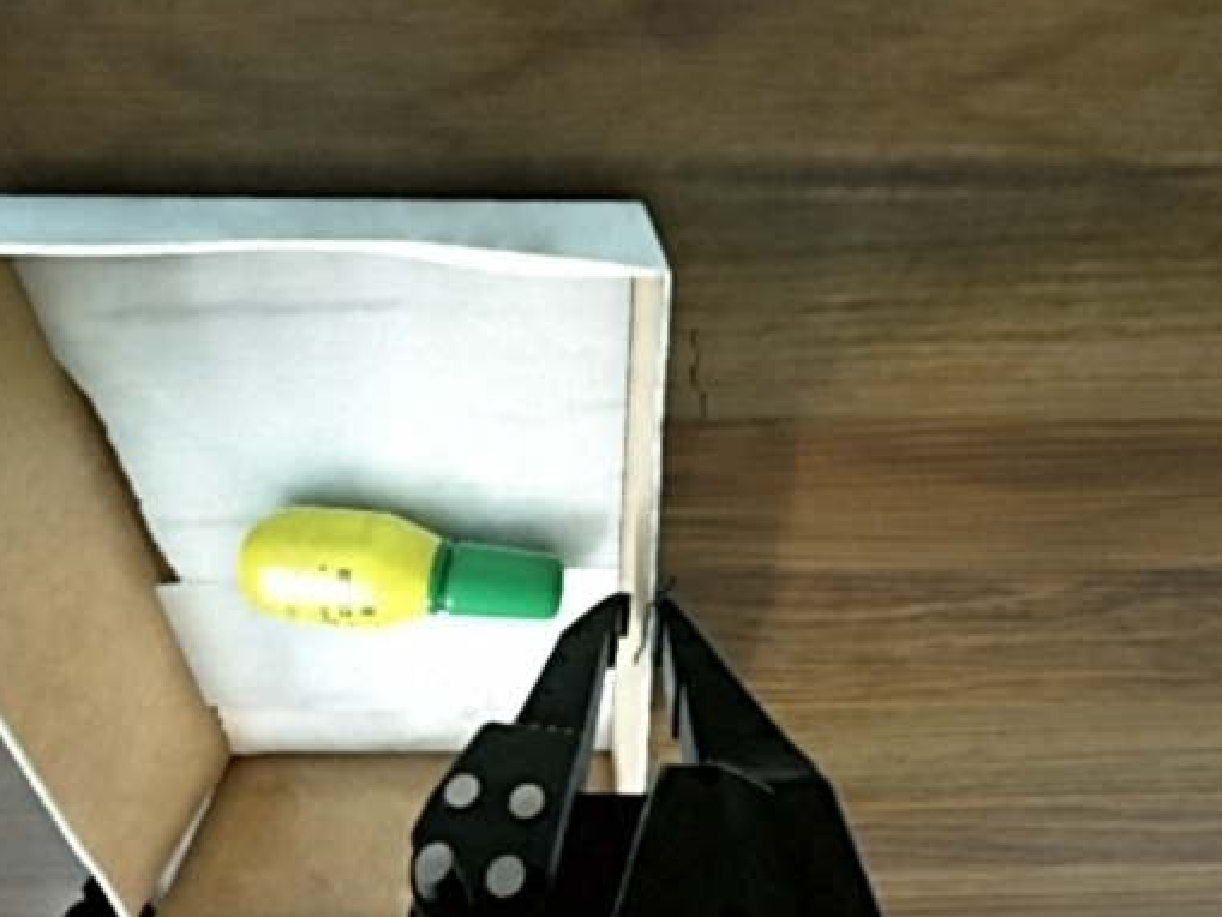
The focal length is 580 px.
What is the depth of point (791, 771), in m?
0.10
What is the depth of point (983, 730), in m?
0.26
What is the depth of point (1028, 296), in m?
0.17
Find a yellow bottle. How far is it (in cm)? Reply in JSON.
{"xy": [368, 562], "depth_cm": 17.1}
